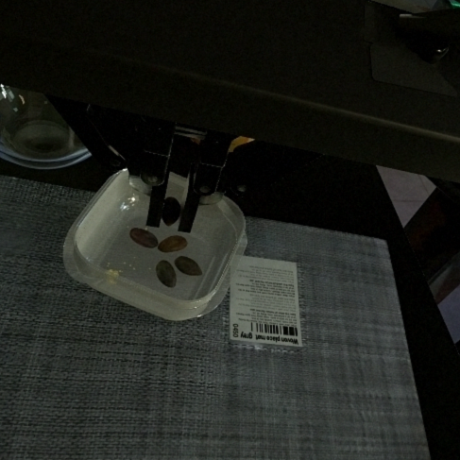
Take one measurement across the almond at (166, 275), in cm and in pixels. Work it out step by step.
Actual span: about 1.9 cm
Opposite edges: (159, 260), (173, 288)
Span in pixels = sqrt((173 - 159)^2 + (288 - 260)^2) = 31 px
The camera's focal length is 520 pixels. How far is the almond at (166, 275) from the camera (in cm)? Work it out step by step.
Distance from the camera = focal length * actual span / span in pixels = 520 * 1.9 / 31 = 31.9 cm
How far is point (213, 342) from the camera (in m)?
0.298
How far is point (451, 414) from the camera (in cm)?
32.4
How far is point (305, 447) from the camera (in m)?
0.279
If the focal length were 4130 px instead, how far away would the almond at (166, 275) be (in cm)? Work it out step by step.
Distance from the camera = focal length * actual span / span in pixels = 4130 * 1.9 / 31 = 253.1 cm
